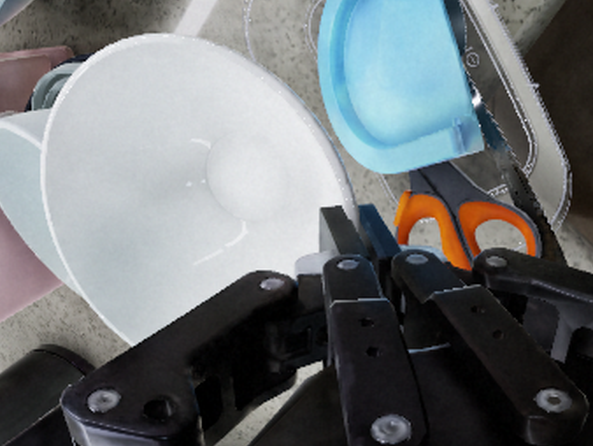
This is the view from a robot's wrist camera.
Query: How far does the camera sit from the point at <102, 107>? Use centimeters. Round it.
Result: Around 19 cm.
Query: distance between the point at <564, 392> and the point at <267, 222>? Use centimeters. Round it.
Result: Around 17 cm.
Query: Looking at this photo, would you say the point at <372, 308> is nearer to the camera than the point at <267, 222>?
Result: Yep.
Query: Distance of the point at <306, 411> relative to the point at <313, 348>? Use centimeters. Round it.
Result: Around 4 cm.
Query: What's the spatial distance between the point at <372, 308> and the point at <267, 237>? Use centimeters. Round it.
Result: Around 13 cm.
Query: Depth of the point at <564, 392> from the viewer? Use centimeters. Round it.
Result: Around 8 cm.
Query: Estimate the distance from the camera to the point at <306, 411>. Use centimeters. Round it.
Result: Around 9 cm.
